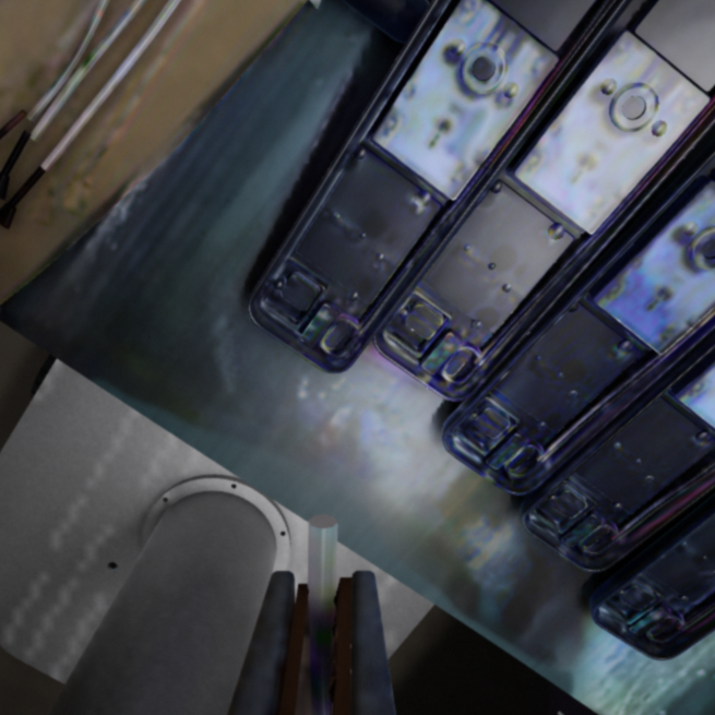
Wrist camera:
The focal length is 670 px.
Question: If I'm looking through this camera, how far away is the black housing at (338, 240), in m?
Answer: 0.387 m.

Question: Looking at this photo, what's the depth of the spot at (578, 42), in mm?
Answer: Estimated at 323 mm.

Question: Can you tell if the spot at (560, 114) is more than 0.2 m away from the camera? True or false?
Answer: True

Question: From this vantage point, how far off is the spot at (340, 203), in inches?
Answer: About 14.9 in.

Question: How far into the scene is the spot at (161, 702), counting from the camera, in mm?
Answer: Depth: 493 mm.

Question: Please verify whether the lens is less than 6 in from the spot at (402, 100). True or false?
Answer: False

